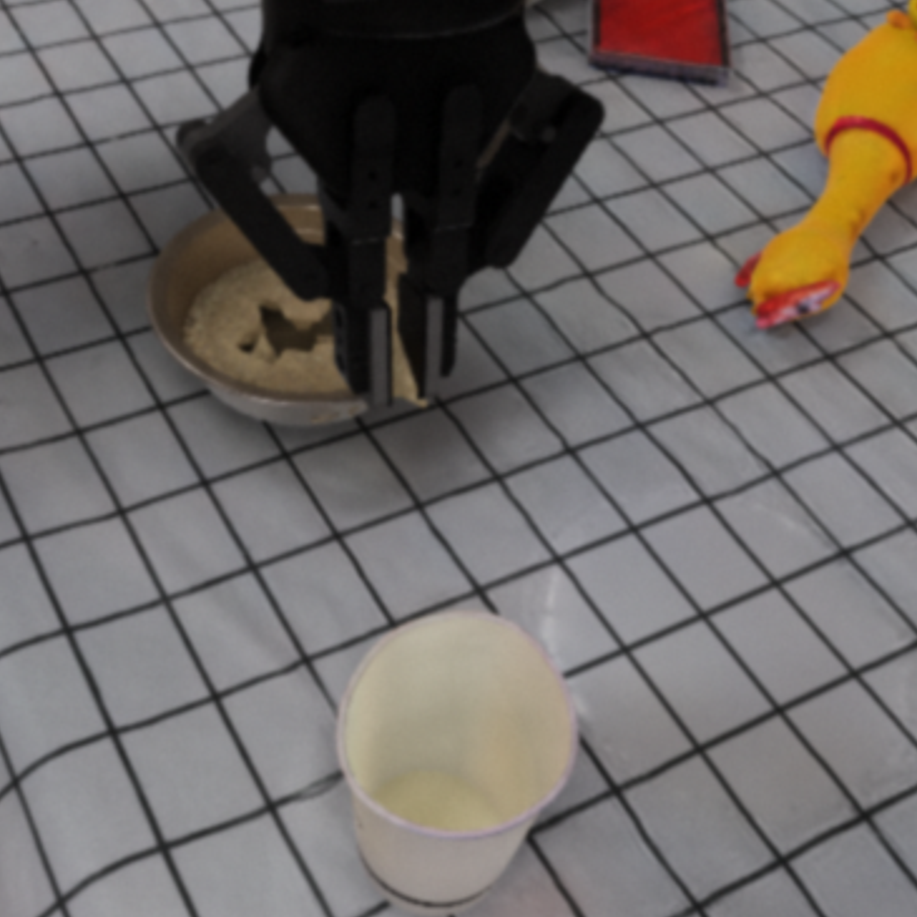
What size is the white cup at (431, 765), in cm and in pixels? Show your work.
True span ≈ 9.3 cm
Opposite edges: (361, 864), (527, 633)
Span in pixels = sqrt((527 - 361)^2 + (864 - 633)^2) = 284 px
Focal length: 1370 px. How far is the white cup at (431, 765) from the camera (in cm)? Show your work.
Distance = focal length * true span / span in pixels = 1370 * 9.3 / 284 = 44.9 cm
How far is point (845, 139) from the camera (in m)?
0.72
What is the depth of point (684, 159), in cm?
75.8
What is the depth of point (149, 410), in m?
0.60
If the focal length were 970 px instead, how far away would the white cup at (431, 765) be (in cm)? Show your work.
Distance = focal length * true span / span in pixels = 970 * 9.3 / 284 = 31.8 cm
